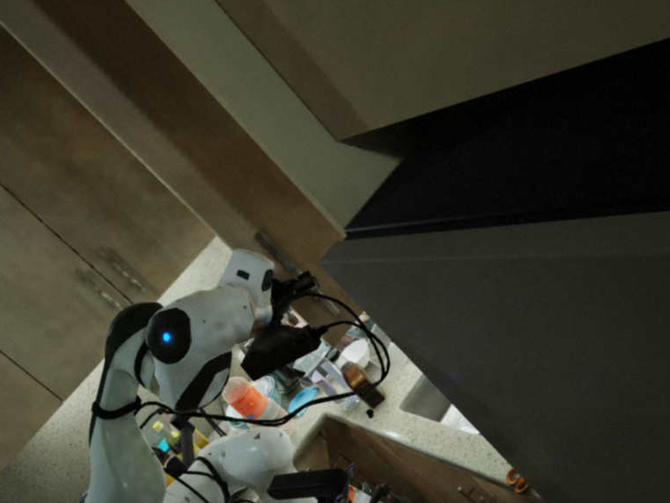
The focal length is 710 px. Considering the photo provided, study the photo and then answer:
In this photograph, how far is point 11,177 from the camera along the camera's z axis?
217.0 centimetres

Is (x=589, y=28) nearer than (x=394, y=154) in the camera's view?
Yes

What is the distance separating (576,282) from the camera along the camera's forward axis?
501mm

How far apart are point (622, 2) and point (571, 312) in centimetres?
22.4

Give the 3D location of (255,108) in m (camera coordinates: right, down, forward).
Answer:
(-0.089, -0.162, 0.803)

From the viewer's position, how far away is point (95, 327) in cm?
228.4

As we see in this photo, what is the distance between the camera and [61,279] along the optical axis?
223.6 cm

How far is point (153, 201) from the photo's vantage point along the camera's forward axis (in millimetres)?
2379

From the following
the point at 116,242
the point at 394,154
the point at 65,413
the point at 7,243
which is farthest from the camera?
the point at 65,413

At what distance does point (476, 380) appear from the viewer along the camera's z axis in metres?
0.781

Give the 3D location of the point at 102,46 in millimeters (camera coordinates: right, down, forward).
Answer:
(-349, -308, 1070)

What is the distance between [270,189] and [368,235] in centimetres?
44.8

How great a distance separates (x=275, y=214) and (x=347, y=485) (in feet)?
2.900

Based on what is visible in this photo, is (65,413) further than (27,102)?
Yes

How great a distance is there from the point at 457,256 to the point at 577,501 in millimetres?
460

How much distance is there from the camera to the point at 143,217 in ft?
7.751

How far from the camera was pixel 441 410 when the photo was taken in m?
2.140

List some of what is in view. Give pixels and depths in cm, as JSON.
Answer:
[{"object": "brown tea bottle", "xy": [353, 372], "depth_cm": 209.6}]
